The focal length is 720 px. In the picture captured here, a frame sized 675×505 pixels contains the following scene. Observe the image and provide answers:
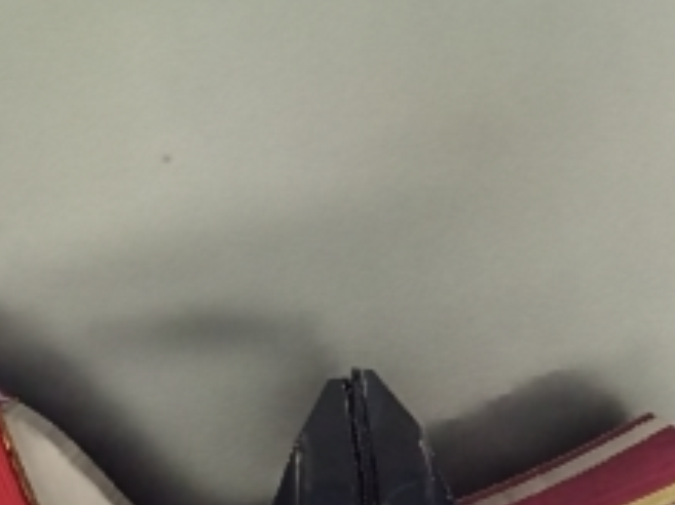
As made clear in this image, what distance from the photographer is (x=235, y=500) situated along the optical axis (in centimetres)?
12.5

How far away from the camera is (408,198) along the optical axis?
0.12 meters

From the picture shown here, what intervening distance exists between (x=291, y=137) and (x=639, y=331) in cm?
7.5

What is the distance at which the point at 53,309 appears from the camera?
0.12m

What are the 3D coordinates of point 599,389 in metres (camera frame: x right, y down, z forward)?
(0.050, 0.026, 0.128)

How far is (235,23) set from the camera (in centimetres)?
12.2

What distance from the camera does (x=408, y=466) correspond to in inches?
3.48

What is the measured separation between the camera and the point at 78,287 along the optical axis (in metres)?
0.12

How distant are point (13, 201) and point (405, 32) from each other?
0.08 meters

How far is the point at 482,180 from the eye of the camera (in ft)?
0.41

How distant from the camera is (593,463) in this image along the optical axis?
113 millimetres

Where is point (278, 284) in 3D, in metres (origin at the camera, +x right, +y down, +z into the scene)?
(-0.010, 0.006, 0.124)

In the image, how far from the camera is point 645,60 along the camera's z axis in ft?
0.41

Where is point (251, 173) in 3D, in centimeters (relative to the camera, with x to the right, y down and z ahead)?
(-1.5, -1.4, 12.3)
